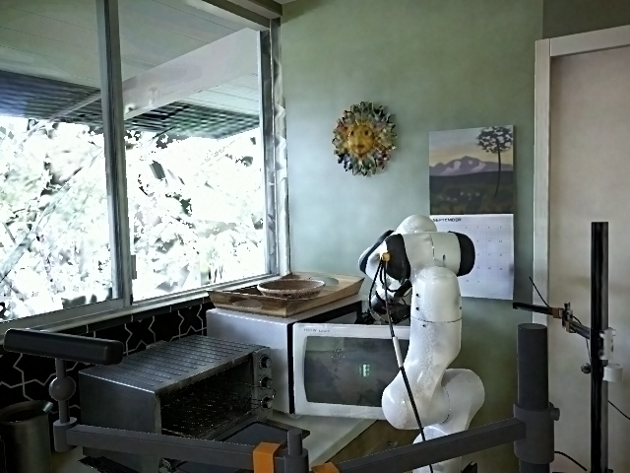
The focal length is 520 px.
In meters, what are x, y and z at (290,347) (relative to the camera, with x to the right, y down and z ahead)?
(-0.075, 0.342, 1.602)

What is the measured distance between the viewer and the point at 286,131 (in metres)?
2.311

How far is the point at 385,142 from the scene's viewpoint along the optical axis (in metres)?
2.025

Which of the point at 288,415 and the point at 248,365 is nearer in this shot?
the point at 248,365

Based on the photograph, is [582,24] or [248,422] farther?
[582,24]

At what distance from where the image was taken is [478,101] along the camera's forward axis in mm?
1834

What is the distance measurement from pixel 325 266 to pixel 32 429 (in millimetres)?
1284

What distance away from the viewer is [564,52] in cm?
165.9

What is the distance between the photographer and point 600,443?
4.150 feet

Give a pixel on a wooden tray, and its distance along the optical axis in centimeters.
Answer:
[346,282], 205.8 centimeters

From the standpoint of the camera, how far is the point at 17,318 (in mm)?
1422

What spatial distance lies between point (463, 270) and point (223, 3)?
59.22 inches

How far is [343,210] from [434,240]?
3.359ft

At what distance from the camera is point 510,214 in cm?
179.5

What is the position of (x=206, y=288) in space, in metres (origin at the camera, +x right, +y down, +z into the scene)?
(-0.437, 0.208, 2.086)

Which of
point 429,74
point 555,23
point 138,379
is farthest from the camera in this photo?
point 429,74

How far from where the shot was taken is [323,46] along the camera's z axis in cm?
217.0

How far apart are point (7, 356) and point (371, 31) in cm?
166.6
